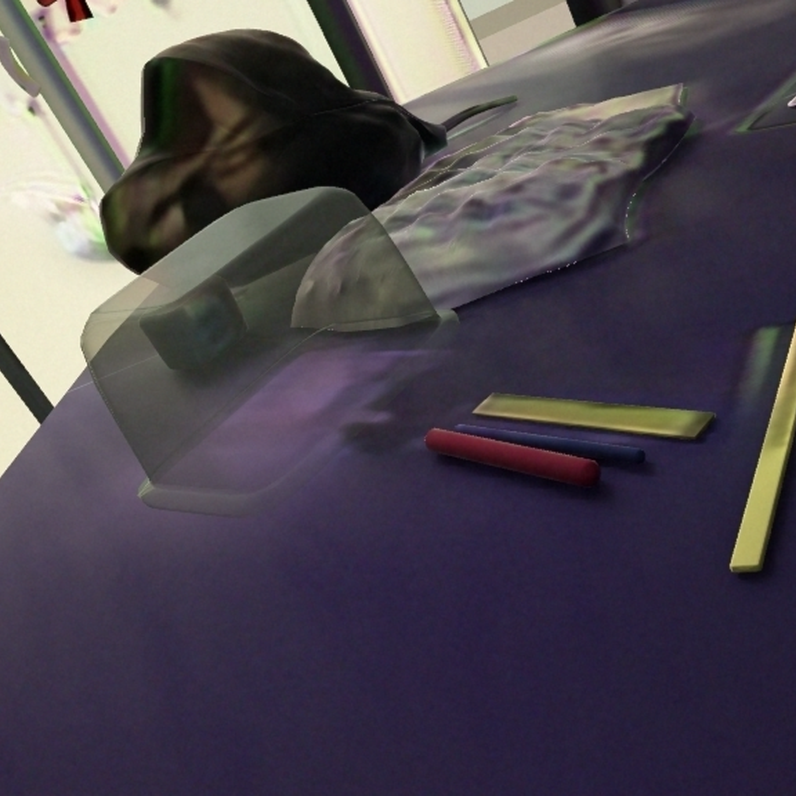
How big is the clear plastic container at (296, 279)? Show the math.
Real span: about 22.2 cm
Edge pixels: (134, 452), (390, 237)
Apparent span = sqrt((390 - 134)^2 + (452 - 237)^2) = 334 px
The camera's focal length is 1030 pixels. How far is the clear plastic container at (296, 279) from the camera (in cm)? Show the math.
Distance = focal length * real span / apparent span = 1030 * 22.2 / 334 = 68.5 cm
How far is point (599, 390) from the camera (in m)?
0.578
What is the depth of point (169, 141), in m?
0.985
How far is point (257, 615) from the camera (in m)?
0.530
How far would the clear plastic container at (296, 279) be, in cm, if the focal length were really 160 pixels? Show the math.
Distance = focal length * real span / apparent span = 160 * 22.2 / 334 = 10.6 cm
